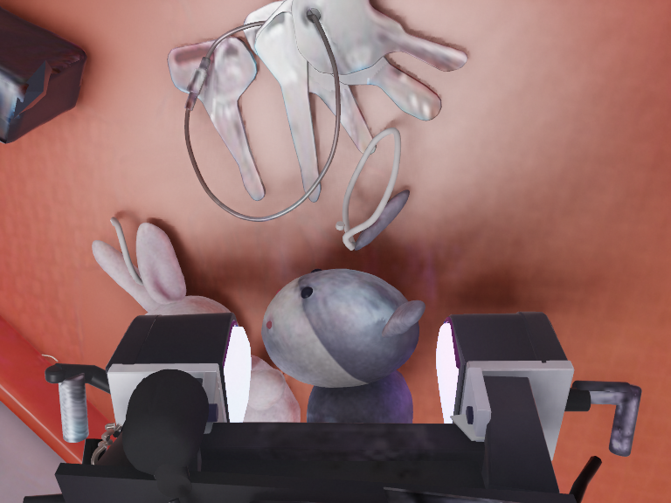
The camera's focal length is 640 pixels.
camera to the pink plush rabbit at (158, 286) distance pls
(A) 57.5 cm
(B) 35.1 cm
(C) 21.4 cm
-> (C) 21.4 cm
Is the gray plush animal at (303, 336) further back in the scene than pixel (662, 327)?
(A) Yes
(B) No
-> (B) No
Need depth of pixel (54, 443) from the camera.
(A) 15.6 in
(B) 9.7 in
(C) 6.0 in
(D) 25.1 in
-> (B) 9.7 in
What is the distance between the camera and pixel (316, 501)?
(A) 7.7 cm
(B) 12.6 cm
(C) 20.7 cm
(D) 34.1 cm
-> (B) 12.6 cm
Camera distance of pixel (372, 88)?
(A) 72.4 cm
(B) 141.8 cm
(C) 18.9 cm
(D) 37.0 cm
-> (C) 18.9 cm
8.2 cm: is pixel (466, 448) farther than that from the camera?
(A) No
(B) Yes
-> (B) Yes
